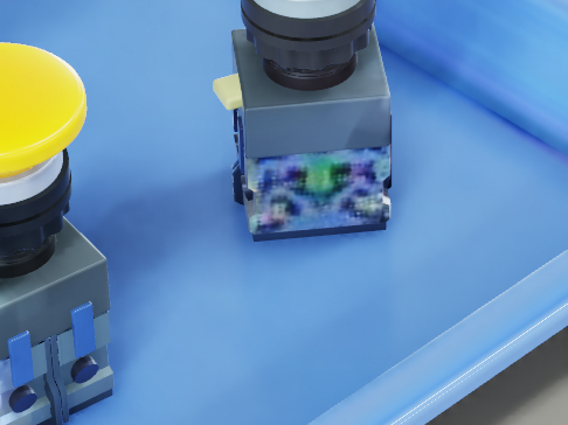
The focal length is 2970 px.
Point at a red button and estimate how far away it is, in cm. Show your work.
Position in the image: (293, 169)
Endpoints: (232, 68), (384, 71)
Apparent span = √((384 − 232)² + (71 − 68)²) = 152 px
True span ≈ 3.3 cm
Distance from the camera = focal length × true span ÷ apparent span = 2970 × 3.3 ÷ 152 = 64.5 cm
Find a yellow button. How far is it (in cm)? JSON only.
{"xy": [26, 329], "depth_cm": 60.1}
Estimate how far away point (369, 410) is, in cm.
58.2
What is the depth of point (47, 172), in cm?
58.6
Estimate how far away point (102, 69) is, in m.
0.72
